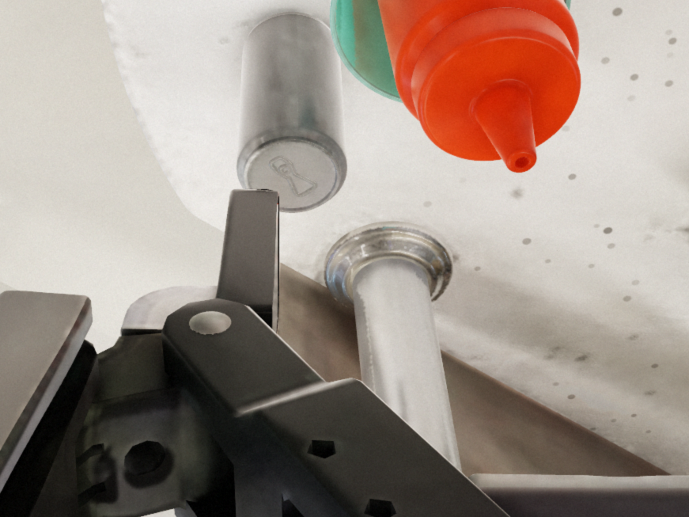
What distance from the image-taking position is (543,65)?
0.189 metres

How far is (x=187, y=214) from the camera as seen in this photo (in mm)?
1091

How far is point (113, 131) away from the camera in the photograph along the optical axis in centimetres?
101.0

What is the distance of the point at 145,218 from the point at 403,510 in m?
1.032

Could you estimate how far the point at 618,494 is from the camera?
9.7cm

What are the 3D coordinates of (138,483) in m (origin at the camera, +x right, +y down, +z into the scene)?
(-0.024, 0.026, 0.120)

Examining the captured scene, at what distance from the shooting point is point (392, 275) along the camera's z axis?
33.7 centimetres

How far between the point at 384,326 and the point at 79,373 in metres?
0.216

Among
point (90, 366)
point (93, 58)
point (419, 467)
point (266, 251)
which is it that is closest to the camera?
point (419, 467)

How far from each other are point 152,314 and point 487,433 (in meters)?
0.265

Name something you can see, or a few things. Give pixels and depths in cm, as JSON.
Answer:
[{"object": "small gray cylinder", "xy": [301, 96], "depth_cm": 25.8}]

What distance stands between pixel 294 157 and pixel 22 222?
35.37 inches

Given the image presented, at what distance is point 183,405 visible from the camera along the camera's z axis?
0.383ft

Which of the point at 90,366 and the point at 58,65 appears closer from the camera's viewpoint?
the point at 90,366

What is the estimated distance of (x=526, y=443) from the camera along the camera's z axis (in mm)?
391

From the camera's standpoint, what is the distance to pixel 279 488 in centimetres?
9.6

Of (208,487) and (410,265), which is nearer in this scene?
(208,487)

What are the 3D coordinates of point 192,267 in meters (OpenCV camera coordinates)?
(-0.166, 0.010, 1.146)
